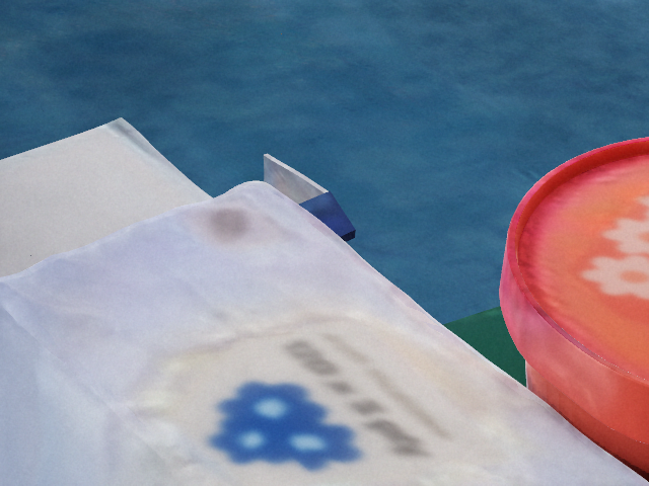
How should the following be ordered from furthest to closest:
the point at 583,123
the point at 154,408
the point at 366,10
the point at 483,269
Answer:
the point at 366,10 → the point at 583,123 → the point at 483,269 → the point at 154,408

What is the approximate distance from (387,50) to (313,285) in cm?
31.6

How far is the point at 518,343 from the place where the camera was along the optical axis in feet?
1.998

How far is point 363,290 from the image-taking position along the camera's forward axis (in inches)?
25.05

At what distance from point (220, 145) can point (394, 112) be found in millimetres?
66

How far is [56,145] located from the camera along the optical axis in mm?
867

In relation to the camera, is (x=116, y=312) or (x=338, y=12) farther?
(x=338, y=12)

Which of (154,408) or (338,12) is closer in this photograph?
(154,408)

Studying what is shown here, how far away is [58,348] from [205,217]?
0.221ft

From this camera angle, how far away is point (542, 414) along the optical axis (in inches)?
23.59

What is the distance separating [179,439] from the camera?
58.2 cm

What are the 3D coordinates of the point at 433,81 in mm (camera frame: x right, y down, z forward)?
(39, -58, 923)

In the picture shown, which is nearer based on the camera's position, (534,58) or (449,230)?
(449,230)

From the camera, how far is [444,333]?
626mm

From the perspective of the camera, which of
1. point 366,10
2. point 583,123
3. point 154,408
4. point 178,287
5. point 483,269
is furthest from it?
point 366,10

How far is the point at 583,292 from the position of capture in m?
0.611

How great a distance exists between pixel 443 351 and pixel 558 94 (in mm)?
318

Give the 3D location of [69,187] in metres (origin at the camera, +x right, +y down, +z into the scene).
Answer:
(-0.084, -0.018, 0.846)

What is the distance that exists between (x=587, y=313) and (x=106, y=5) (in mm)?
394

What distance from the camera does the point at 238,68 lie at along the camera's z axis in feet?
3.029

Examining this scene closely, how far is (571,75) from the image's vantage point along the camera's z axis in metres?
0.933

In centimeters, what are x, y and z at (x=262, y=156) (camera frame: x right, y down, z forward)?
(-2.1, -3.0, 87.5)

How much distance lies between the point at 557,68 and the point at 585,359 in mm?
363
